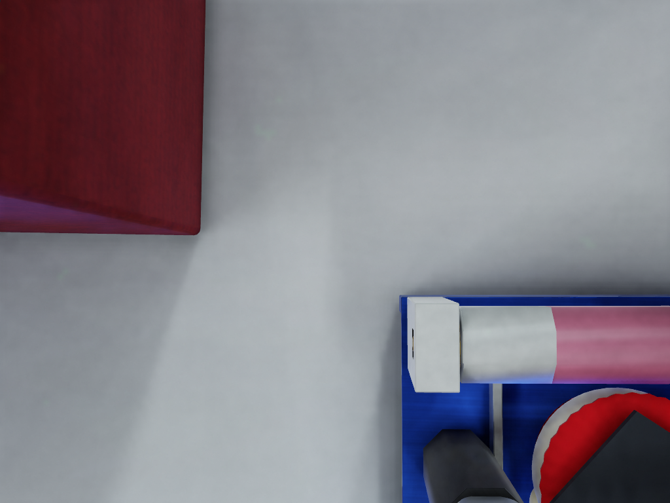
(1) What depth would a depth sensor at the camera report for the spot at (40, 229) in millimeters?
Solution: Roughly 271 millimeters.
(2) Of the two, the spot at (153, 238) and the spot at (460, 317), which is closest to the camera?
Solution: The spot at (460, 317) is closest.
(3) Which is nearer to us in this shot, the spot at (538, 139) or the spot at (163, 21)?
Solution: the spot at (163, 21)
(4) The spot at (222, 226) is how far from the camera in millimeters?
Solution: That's 295 millimeters.
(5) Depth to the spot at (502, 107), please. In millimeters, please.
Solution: 290 millimeters from the camera.
